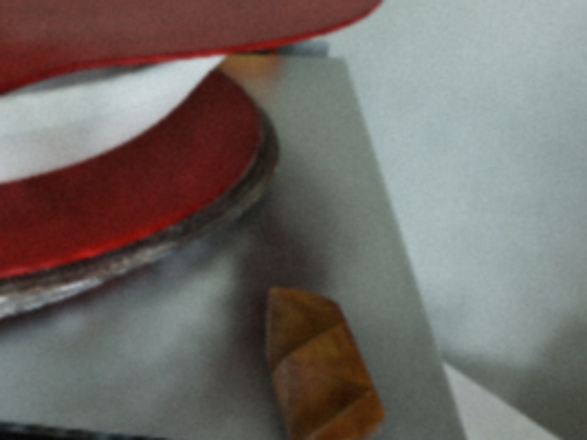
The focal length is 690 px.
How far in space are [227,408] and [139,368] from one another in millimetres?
36

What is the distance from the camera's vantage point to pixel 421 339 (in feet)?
0.91

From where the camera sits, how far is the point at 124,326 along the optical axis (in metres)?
0.26

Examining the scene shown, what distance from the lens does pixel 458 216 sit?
0.70 metres

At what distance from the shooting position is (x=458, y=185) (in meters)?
0.69

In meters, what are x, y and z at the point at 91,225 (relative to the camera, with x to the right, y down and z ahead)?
(-0.090, 0.002, 0.291)

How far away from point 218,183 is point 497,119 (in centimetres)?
38.1

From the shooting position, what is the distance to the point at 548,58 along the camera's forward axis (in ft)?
2.05

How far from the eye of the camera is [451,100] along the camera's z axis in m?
0.65

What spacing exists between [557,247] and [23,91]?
1.708 feet

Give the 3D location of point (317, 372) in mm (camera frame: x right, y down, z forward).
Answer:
(6, 48, 219)

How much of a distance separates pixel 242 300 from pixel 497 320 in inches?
20.69

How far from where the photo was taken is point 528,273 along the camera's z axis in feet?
2.39

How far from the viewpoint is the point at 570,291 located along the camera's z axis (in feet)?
2.41
